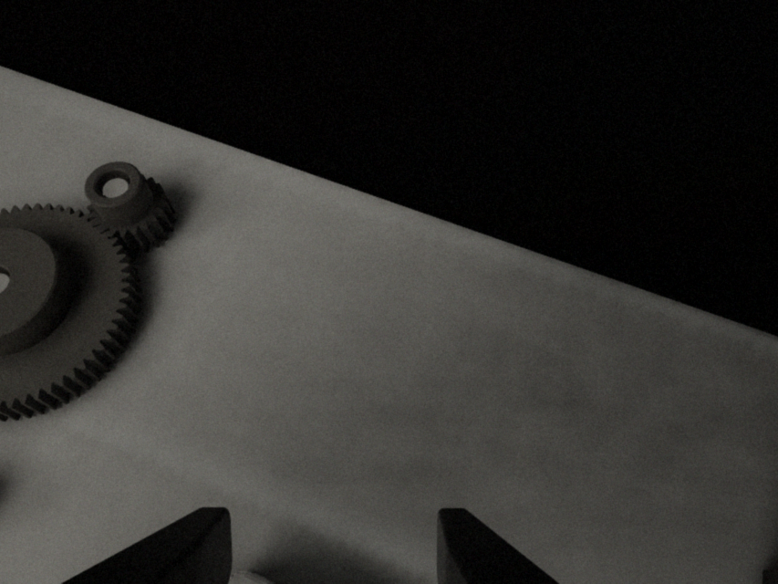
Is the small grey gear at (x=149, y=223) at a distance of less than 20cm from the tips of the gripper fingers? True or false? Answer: True.
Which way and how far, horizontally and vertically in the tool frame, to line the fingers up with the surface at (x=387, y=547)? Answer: 0.8cm right, 3.3cm down.
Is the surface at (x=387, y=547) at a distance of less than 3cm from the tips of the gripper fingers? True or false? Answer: False.
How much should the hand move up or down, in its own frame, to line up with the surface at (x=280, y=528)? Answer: 2.9cm down.
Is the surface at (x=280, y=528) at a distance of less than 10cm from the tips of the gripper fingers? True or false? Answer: True.
